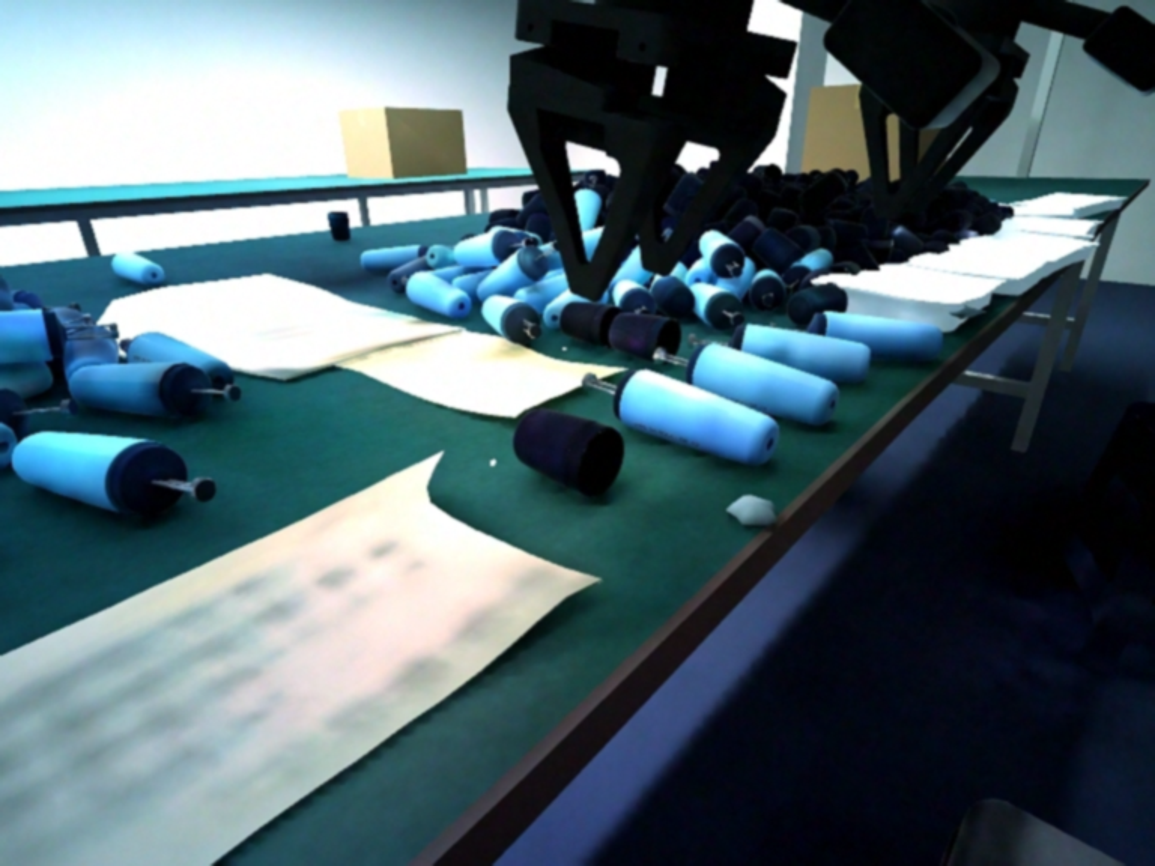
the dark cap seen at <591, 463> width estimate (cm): 3.4
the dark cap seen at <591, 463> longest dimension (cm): 5.7
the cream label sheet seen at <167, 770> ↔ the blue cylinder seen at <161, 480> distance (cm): 16.0
